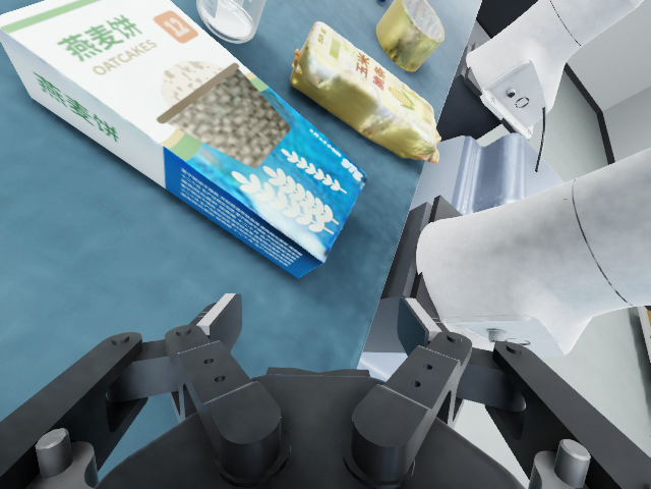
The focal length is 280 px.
Input: What's the z-distance of the yellow tape roll at (418, 32) from the camera, in meters? Digits only.
Output: 0.381
Input: depth of the yellow snack pack at (344, 87)
Measure in meters. Digits only.
Output: 0.279
Input: i need the depth for the surface at (355, 173)
Measure in meters. Digits only.
Output: 0.233
Input: I'm checking: the surface at (487, 233) further than 0.5 m from the camera? (yes/no)
Output: No.
Input: Let me know whether the surface at (598, 206) is farther from the camera than 0.09 m. (yes/no)
Output: Yes.
Input: Pick the farther one: the surface at (492, 58) or the surface at (454, 354).
Output: surface at (492, 58)
Input: If you measured from the camera, how much farther would the surface at (491, 166) be than the surface at (507, 422), in meters? Digits only.
Output: 0.425
